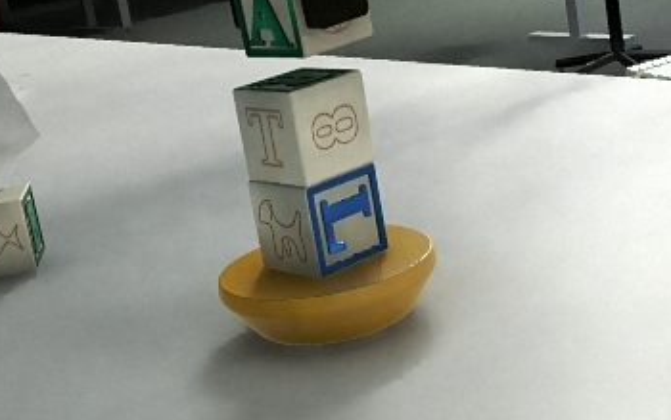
Is the surface at (110, 340) less than 40 in out from the lens? (yes/no)
Answer: Yes.
Determine whether the surface at (650, 309) is positioned farther from the camera than the surface at (108, 196). (yes/no)
Answer: No.
Need depth of the surface at (340, 2) from the camera. Round it.
Answer: 17 in.
Tell me the distance from the camera to the surface at (635, 273). Round it.
Answer: 18 in.
camera to the surface at (254, 263) distance pls
Round it.
Answer: 18 in.
From the camera, how far is the surface at (614, 233)? Round it.
Answer: 20 in.
Any idea how far the surface at (108, 196) is from the surface at (614, 233)? Round it.
Answer: 11 in.
